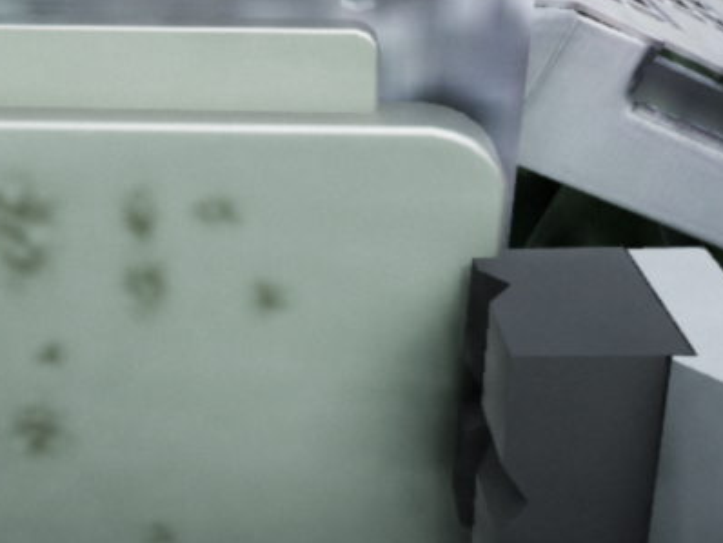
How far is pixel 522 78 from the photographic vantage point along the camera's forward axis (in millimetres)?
84

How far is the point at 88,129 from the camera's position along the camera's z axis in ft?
0.258

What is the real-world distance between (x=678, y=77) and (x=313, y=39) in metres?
0.066

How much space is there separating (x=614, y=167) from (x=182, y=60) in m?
0.070

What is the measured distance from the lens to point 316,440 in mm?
91

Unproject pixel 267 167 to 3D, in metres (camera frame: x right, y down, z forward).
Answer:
(-0.005, -0.006, 0.081)

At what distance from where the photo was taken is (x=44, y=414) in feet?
0.290

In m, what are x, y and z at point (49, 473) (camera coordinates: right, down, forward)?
(-0.020, 0.013, 0.091)

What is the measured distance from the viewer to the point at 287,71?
0.080 m

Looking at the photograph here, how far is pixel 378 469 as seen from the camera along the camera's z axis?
9.2 cm

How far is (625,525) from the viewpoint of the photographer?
78 mm

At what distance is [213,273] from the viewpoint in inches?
3.31

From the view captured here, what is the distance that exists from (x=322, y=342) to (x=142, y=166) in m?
0.016

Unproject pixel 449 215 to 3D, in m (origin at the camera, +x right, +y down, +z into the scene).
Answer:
(0.005, -0.003, 0.083)

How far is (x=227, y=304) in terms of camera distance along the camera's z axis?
85 mm
